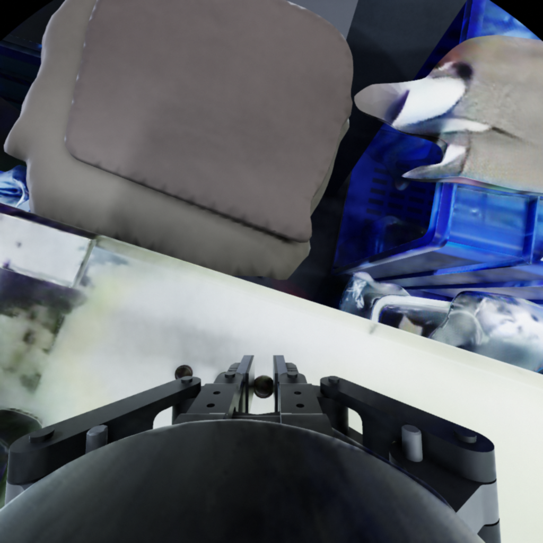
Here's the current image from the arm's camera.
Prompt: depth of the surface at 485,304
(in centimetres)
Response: 56.9

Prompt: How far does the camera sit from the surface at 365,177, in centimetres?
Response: 97.4

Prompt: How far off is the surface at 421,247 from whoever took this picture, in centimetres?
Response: 38.7

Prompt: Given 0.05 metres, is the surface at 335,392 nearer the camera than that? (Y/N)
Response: N.

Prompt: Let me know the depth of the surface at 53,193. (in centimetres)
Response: 32.5

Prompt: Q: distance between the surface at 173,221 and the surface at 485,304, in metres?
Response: 0.704

